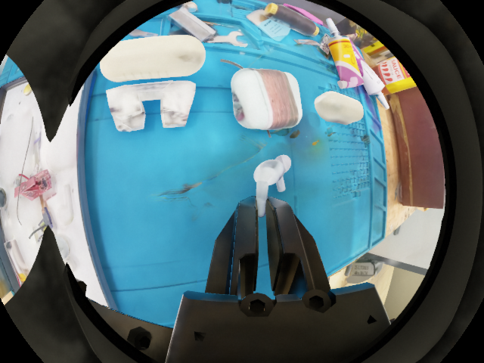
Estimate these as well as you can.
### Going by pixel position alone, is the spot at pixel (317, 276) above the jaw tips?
No.

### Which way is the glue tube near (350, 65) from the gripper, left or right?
The answer is right.

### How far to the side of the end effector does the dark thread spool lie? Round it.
For the dark thread spool: 5 cm to the right.

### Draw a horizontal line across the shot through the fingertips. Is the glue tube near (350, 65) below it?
No.

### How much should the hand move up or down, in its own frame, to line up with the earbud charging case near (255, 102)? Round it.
The TCP, moving up or down in gripper coordinates to center on the earbud charging case near (255, 102), needs to go 5 cm up.

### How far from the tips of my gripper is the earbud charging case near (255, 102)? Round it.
I estimate 6 cm.

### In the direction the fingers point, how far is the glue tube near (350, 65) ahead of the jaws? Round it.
Approximately 11 cm.

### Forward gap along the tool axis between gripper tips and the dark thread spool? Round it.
11 cm forward.

